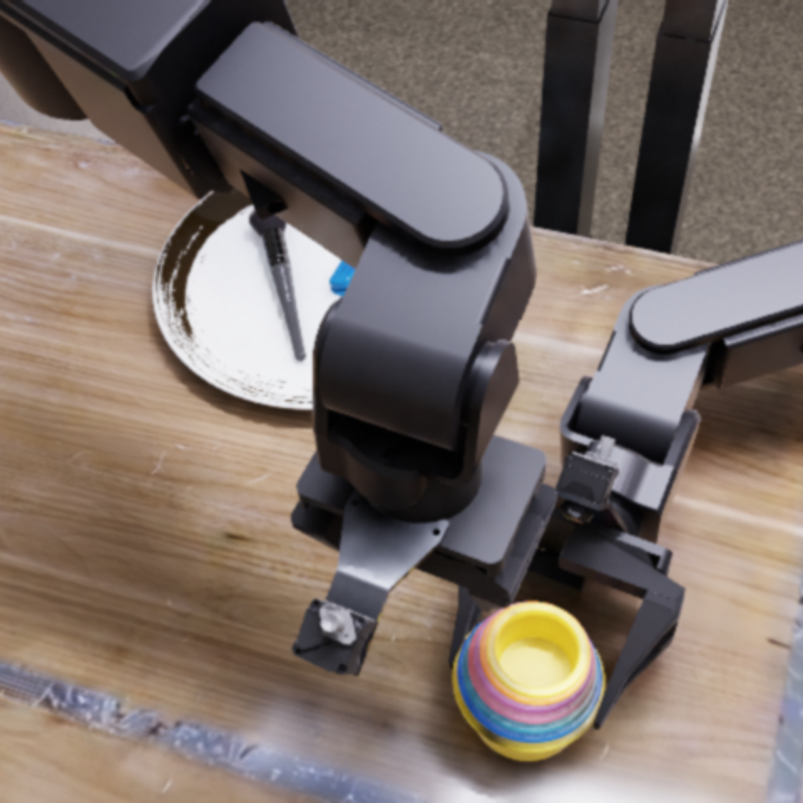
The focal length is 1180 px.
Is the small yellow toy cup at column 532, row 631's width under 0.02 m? No
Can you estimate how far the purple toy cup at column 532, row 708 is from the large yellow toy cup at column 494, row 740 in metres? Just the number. 0.033
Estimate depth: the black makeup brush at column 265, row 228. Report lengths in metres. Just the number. 0.916
